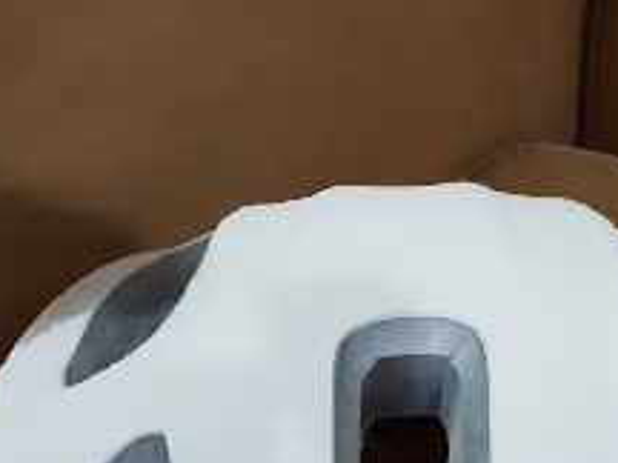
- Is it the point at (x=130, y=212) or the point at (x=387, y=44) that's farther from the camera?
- the point at (x=387, y=44)
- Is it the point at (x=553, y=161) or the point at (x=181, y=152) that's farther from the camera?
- the point at (x=553, y=161)
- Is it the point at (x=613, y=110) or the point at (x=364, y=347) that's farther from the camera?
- the point at (x=613, y=110)
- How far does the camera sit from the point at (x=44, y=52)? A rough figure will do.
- 23 cm
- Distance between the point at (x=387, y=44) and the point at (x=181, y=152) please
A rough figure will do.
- 9 cm
